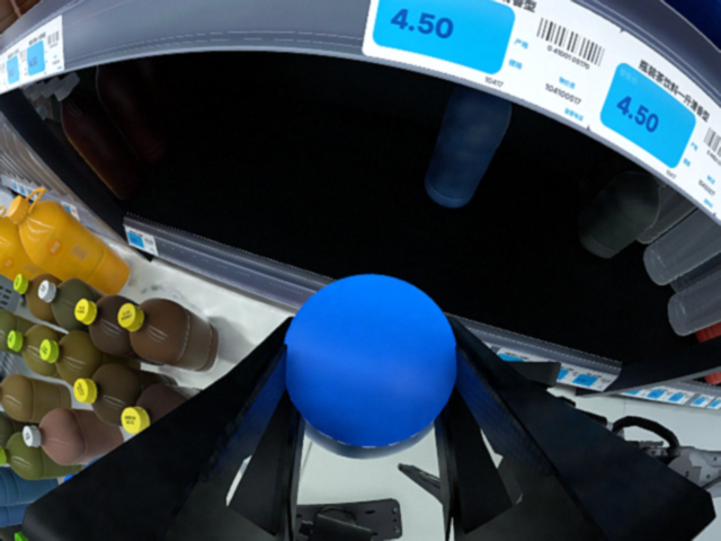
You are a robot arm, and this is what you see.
estimated depth of the dark reddish-brown bottle near 124,174 - 415 millimeters
farther item, point 372,391 vs point 231,131 - Point 231,131
depth of point 179,223 - 447 millimeters
point 231,223 depth - 448 millimeters
measured depth of point 288,422 - 74 millimeters
camera depth of point 370,399 - 65 millimeters
range to point 25,386 - 293 millimeters
